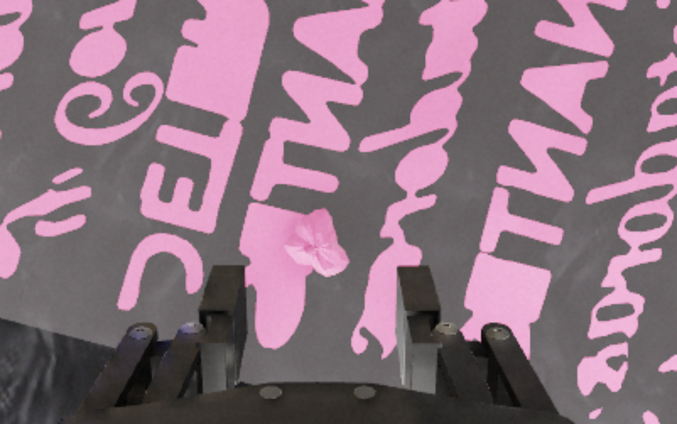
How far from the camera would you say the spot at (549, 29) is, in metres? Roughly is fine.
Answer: Around 0.24 m.
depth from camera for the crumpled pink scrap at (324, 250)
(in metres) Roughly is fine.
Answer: The crumpled pink scrap at (324, 250) sits about 0.24 m away.
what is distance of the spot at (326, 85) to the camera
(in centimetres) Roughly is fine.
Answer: Looks like 24 cm.
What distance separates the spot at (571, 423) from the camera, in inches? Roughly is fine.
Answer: I'd say 6 in.
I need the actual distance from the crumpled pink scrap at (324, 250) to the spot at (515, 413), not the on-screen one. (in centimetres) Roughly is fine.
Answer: Estimated: 9 cm.
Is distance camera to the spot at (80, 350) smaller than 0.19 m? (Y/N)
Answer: N
